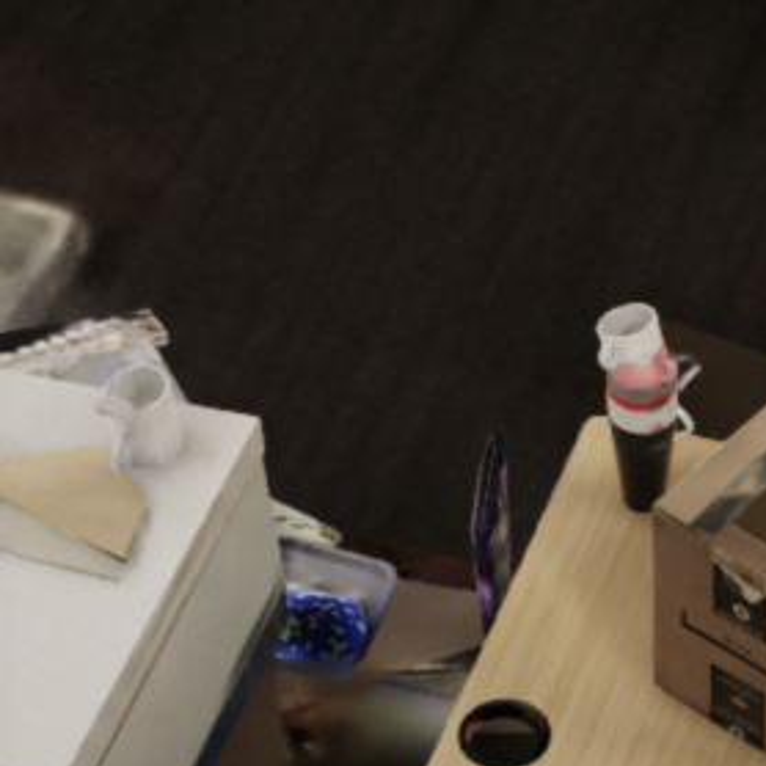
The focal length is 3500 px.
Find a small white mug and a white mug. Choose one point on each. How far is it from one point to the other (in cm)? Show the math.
Small white mug: at (637, 337), depth ≈ 357.1 cm
White mug: at (155, 422), depth ≈ 351.3 cm
Gap in the image plane ≈ 49.1 cm
Depth gap = 357.1 - 351.3 = 5.8 cm
Distance = sqrt(gap in the image plane^2 + depth gap^2) = sqrt(49.1^2 + 5.8^2) = 49.4 cm
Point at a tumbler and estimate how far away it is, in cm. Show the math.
Pixel: (651, 469)
Edges: (617, 466), (671, 463)
Apparent span = sqrt((671 - 617)^2 + (466 - 463)^2) = 54 px
Real span ≈ 5.8 cm
Distance = focal length * real span / apparent span = 3500 * 5.8 / 54 = 375.9 cm
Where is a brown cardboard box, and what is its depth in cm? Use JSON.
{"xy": [756, 659], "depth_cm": 343.1}
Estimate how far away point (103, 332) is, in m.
4.16
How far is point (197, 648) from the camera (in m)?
3.54
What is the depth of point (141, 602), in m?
3.42
